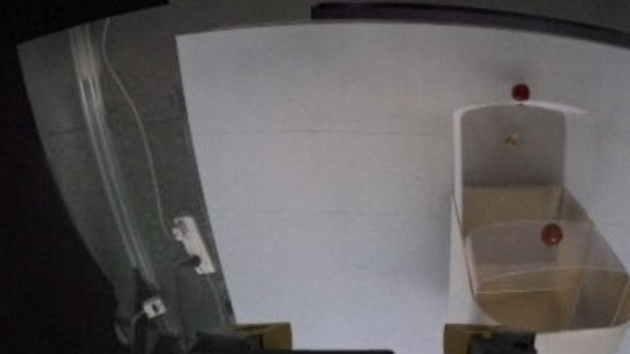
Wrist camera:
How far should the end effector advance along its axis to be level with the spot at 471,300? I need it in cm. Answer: 6.0 cm
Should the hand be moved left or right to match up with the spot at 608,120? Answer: Right
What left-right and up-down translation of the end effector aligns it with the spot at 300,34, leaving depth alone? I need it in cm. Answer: Left 6.2 cm, up 20.2 cm
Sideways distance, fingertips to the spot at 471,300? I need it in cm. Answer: Right 6.9 cm
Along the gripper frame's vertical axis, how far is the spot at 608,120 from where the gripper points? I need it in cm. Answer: Up 13.4 cm
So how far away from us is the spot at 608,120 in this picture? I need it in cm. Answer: 36.4 cm
